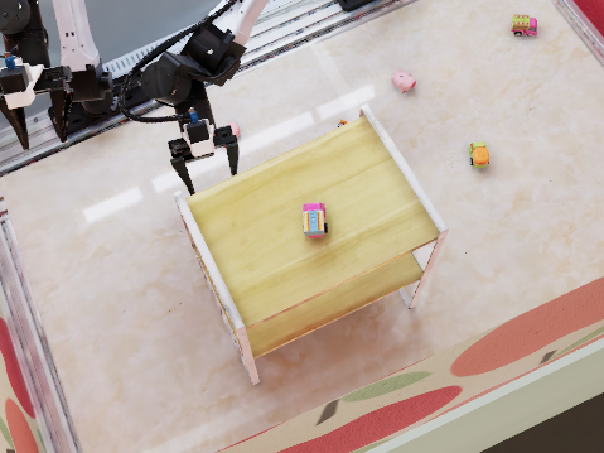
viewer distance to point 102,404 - 132 cm
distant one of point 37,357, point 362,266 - point 37,357
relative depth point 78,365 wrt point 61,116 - 29 cm
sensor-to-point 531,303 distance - 137 cm
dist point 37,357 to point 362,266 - 67 cm
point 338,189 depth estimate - 109 cm
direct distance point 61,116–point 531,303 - 81 cm
